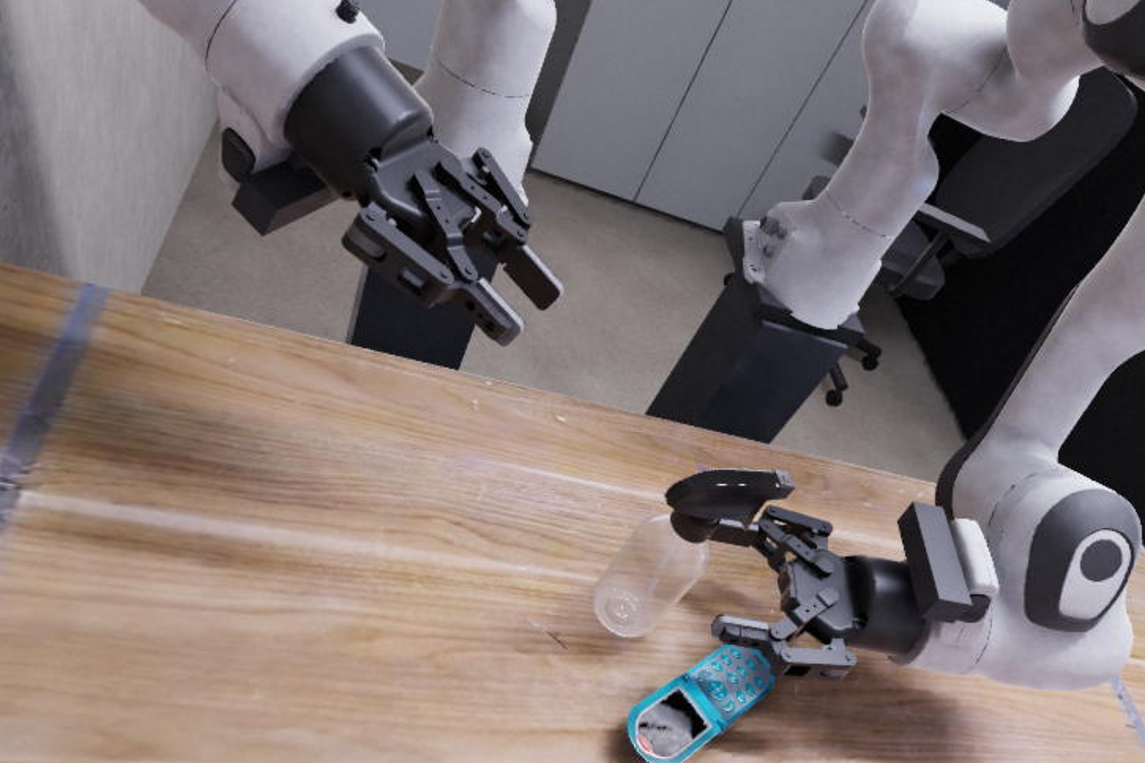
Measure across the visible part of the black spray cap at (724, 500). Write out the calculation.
Physical size ~ 8.9 cm
Endpoints: (670, 515), (793, 482)
Size in the image = sqrt((793 - 670)**2 + (515 - 482)**2) = 127 px
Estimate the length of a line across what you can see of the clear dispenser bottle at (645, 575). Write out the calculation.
Physical size ~ 5.7 cm
Endpoints: (618, 554), (677, 600)
Size in the image = sqrt((677 - 618)**2 + (600 - 554)**2) = 75 px
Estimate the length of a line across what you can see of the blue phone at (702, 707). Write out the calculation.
Physical size ~ 5.7 cm
Endpoints: (679, 676), (722, 734)
Size in the image = sqrt((722 - 679)**2 + (734 - 676)**2) = 72 px
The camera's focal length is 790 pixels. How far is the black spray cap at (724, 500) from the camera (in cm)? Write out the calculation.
Depth = focal length * physical size / size in the image = 790 * 8.9 / 127 = 55.4 cm
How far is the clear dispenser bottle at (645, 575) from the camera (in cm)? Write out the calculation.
Depth = focal length * physical size / size in the image = 790 * 5.7 / 75 = 60.0 cm
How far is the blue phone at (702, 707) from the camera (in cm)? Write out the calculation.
Depth = focal length * physical size / size in the image = 790 * 5.7 / 72 = 62.5 cm
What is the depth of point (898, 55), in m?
0.837
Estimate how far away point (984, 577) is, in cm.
56.1
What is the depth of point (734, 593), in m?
0.724
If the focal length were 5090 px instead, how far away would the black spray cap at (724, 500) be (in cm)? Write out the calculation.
Depth = focal length * physical size / size in the image = 5090 * 8.9 / 127 = 356.7 cm
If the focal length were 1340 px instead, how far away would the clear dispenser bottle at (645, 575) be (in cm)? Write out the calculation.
Depth = focal length * physical size / size in the image = 1340 * 5.7 / 75 = 101.8 cm
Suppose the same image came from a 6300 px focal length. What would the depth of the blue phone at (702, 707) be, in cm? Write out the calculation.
Depth = focal length * physical size / size in the image = 6300 * 5.7 / 72 = 498.8 cm
